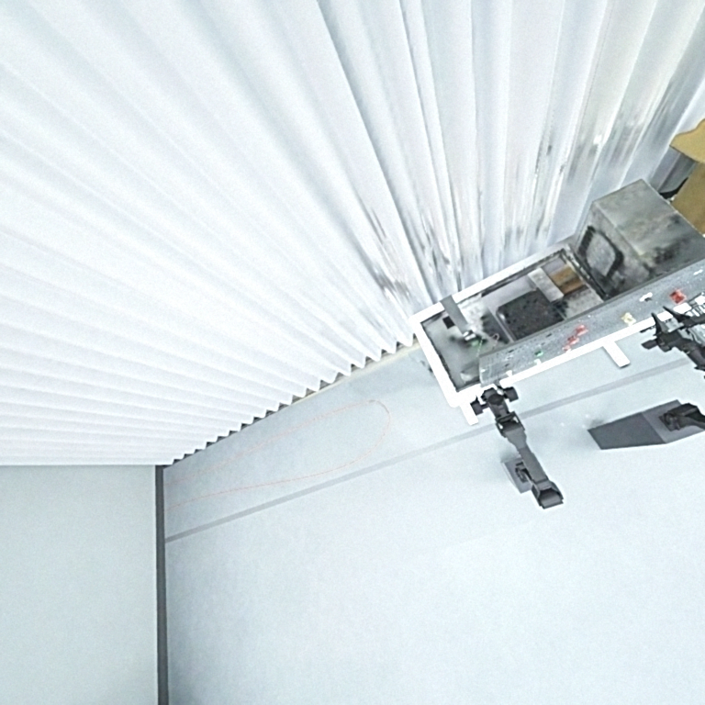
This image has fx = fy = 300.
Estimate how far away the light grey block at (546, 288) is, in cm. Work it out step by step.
Actual size ≈ 20.7 cm
Edges: (531, 271), (557, 301)
Apparent size = sqrt((557 - 531)^2 + (301 - 271)^2) = 40 px
Distance = focal length * actual size / apparent size = 300 * 20.7 / 40 = 155.2 cm
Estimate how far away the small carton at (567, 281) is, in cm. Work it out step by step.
Actual size ≈ 14.3 cm
Edges: (558, 268), (574, 290)
Apparent size = sqrt((574 - 558)^2 + (290 - 268)^2) = 27 px
Distance = focal length * actual size / apparent size = 300 * 14.3 / 27 = 158.9 cm
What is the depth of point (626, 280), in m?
1.277
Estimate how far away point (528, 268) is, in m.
1.600
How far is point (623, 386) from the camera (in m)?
1.986
